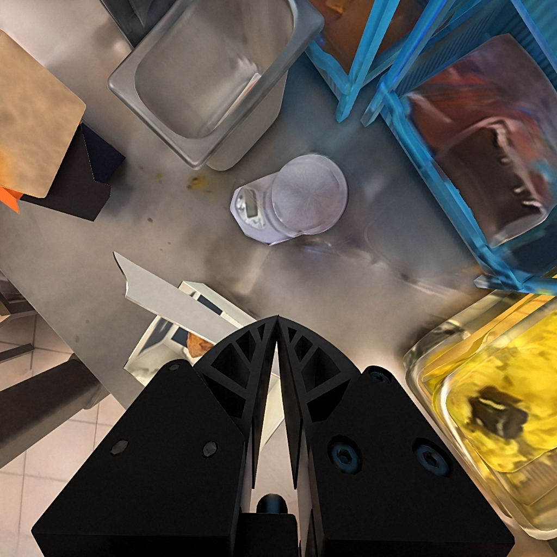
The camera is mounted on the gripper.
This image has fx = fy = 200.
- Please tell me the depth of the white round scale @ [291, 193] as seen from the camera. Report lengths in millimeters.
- Approximately 244 millimeters.
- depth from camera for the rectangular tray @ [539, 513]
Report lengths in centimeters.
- Approximately 24.9 centimeters.
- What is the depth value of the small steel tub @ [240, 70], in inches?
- Approximately 9.7 inches.
